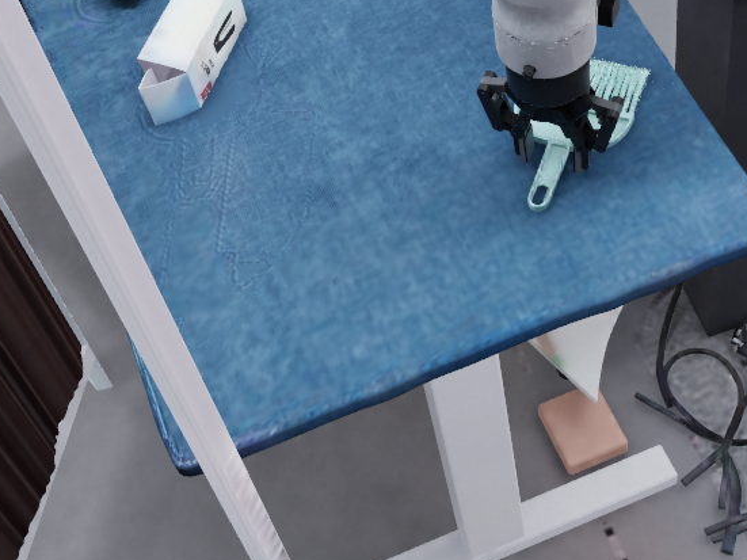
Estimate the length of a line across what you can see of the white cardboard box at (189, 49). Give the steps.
Physical size ≈ 8.5 cm
Opposite edges: (153, 31), (222, 67)
Size in pixels = √((222 − 153)² + (67 − 31)²) = 78 px
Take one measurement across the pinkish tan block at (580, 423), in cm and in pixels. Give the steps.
Physical size ≈ 10.8 cm
Opposite edges: (565, 393), (600, 462)
Size in pixels = √((600 − 565)² + (462 − 393)²) = 77 px
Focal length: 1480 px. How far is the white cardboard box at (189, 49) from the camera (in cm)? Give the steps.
Distance from the camera = focal length × physical size ÷ size in pixels = 1480 × 8.5 ÷ 78 = 161.3 cm
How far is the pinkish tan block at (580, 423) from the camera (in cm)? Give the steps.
Distance from the camera = focal length × physical size ÷ size in pixels = 1480 × 10.8 ÷ 77 = 207.6 cm
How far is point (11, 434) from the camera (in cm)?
187.1
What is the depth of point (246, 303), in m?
1.40
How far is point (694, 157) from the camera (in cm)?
143.1
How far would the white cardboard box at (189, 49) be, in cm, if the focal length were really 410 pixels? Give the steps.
Distance from the camera = focal length × physical size ÷ size in pixels = 410 × 8.5 ÷ 78 = 44.7 cm
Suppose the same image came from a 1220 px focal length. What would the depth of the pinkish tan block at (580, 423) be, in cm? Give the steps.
Distance from the camera = focal length × physical size ÷ size in pixels = 1220 × 10.8 ÷ 77 = 171.1 cm
